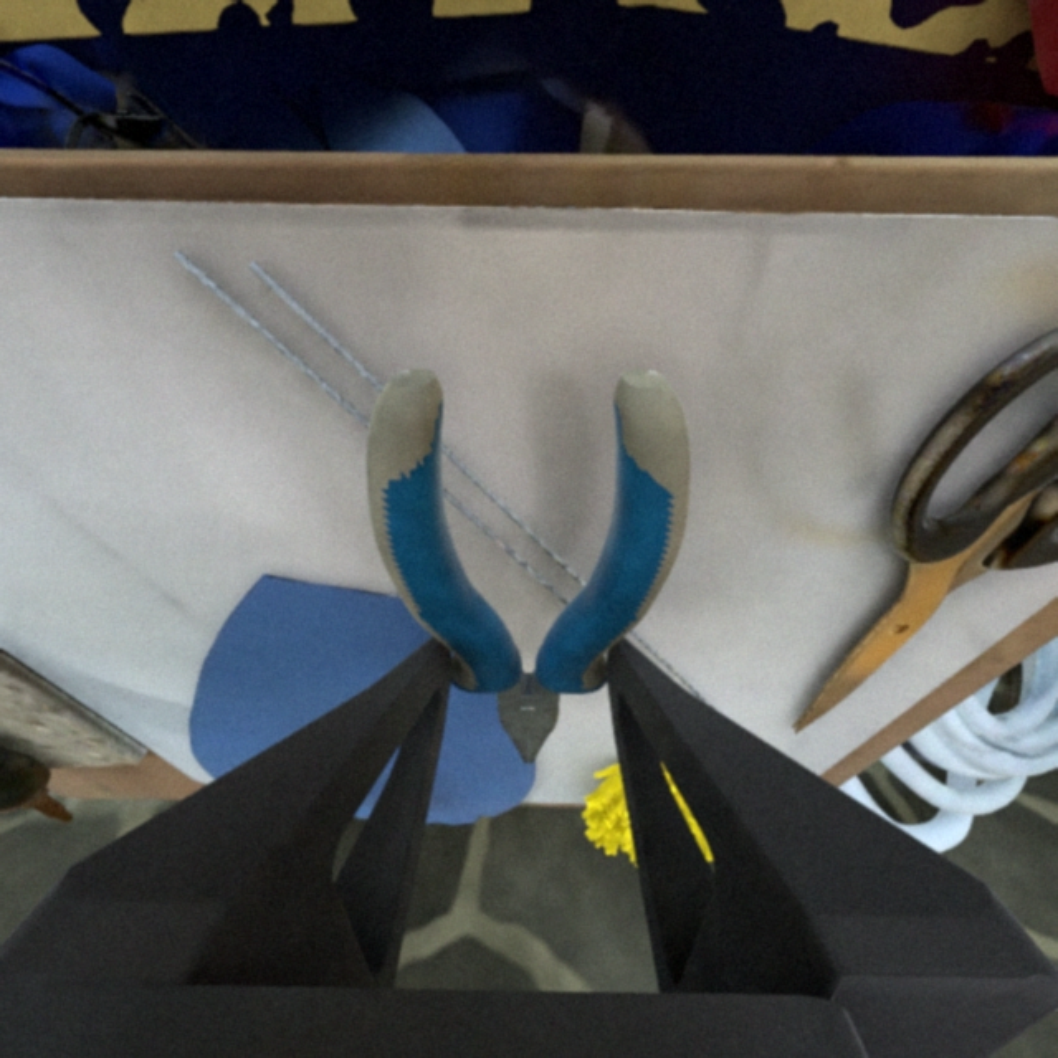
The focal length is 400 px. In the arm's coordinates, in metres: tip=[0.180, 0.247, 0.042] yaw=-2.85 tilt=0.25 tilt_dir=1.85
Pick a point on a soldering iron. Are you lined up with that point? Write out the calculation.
Soldering iron: at (32, 784)
Going straight down, the gripper lands at: (530, 571)
Offset right in the picture ≈ -0.269 m
Offset up in the picture ≈ -0.145 m
Picture right, in the arm's axes = (cos(yaw), sin(yaw)) = (cos(-2.85), sin(-2.85)) = (-0.958, -0.287)
Picture up, in the arm's axes = (-sin(yaw), cos(yaw)) = (0.287, -0.958)
Move = offset right × picture right + offset up × picture up = -0.269 × (-0.958, -0.287) + (-0.145) × (0.287, -0.958) = (0.216, 0.216) m
New position = tip + move = (0.180, 0.247) + (0.216, 0.216) = (0.396, 0.463) m
Length of the move = √(0.216² + 0.216²) = 0.305 m
Lined up (within 0.02 m)? 0.305 ≥ 0.02, so no
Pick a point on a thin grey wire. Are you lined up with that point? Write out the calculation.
Thin grey wire: at (265, 278)
Going straight down, the gripper lands at: (530, 571)
Offset right in the picture ≈ -0.053 m
Offset up in the picture ≈ 0.086 m
Picture right, in the arm's axes = (cos(yaw), sin(yaw)) = (cos(-2.85), sin(-2.85)) = (-0.958, -0.287)
Picture up, in the arm's axes = (-sin(yaw), cos(yaw)) = (0.287, -0.958)
Move = offset right × picture right + offset up × picture up = -0.053 × (-0.958, -0.287) + 0.086 × (0.287, -0.958) = (0.075, -0.067) m
New position = tip + move = (0.180, 0.247) + (0.075, -0.067) = (0.255, 0.180) m
Length of the move = √(0.075² + (-0.067)²) = 0.101 m
Lined up (within 0.02 m)? 0.101 ≥ 0.02, so no
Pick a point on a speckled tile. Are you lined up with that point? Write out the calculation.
Speckled tile: at (58, 729)
Going straight down, the gripper lands at: (530, 571)
Offset right in the picture ≈ -0.235 m
Offset up in the picture ≈ -0.105 m
Picture right, in the arm's axes = (cos(yaw), sin(yaw)) = (cos(-2.85), sin(-2.85)) = (-0.958, -0.287)
Picture up, in the arm's axes = (-sin(yaw), cos(yaw)) = (0.287, -0.958)
Move = offset right × picture right + offset up × picture up = -0.235 × (-0.958, -0.287) + (-0.105) × (0.287, -0.958) = (0.195, 0.168) m
New position = tip + move = (0.180, 0.247) + (0.195, 0.168) = (0.375, 0.415) m
Length of the move = √(0.195² + 0.168²) = 0.257 m
Lined up (within 0.02 m)? 0.257 ≥ 0.02, so no
